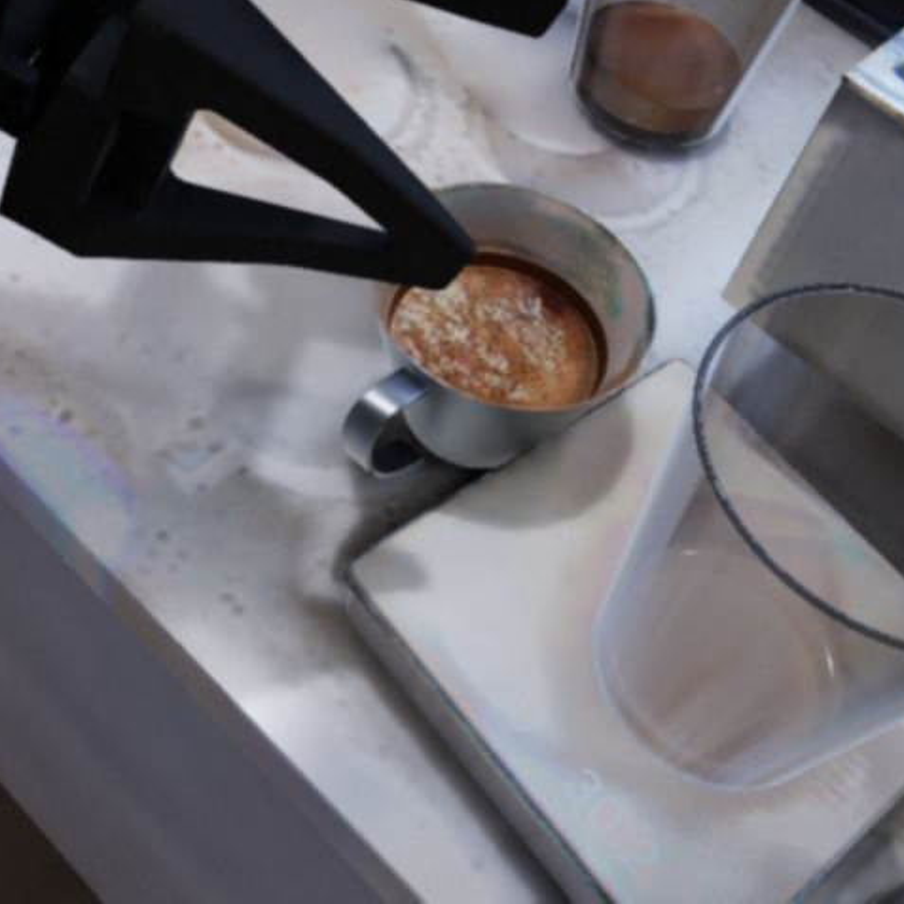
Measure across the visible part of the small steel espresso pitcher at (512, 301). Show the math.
Actual size ≈ 7.5 cm
Opposite edges: (483, 467), (533, 189)
Size in pixels = √((533 − 483)² + (467 − 189)²) = 282 px
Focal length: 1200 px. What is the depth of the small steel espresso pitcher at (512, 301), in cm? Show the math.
Distance = focal length × actual size / size in pixels = 1200 × 7.5 / 282 = 31.9 cm
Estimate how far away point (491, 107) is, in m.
0.41
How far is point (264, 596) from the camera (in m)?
0.30
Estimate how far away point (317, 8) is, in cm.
42.8
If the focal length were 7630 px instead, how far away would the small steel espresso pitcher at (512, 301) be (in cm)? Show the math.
Distance = focal length × actual size / size in pixels = 7630 × 7.5 / 282 = 202.9 cm
